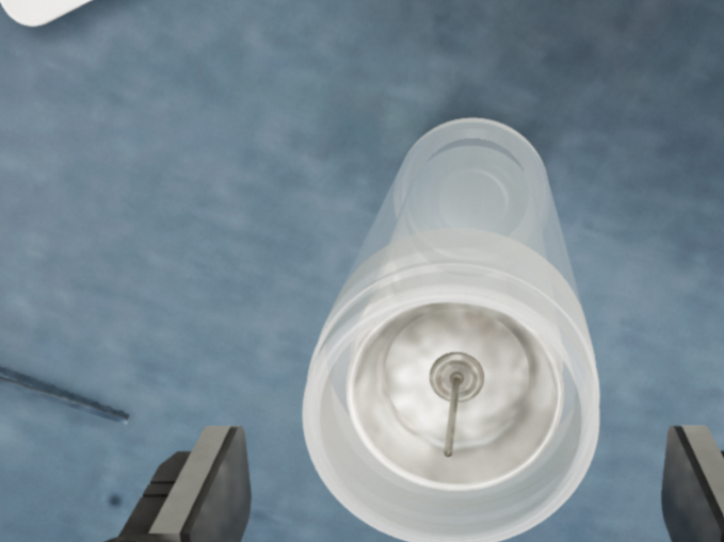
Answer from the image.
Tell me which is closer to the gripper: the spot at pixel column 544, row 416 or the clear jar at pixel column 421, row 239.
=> spot at pixel column 544, row 416
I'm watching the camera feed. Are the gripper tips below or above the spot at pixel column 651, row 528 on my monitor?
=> above
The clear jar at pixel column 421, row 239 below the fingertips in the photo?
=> no
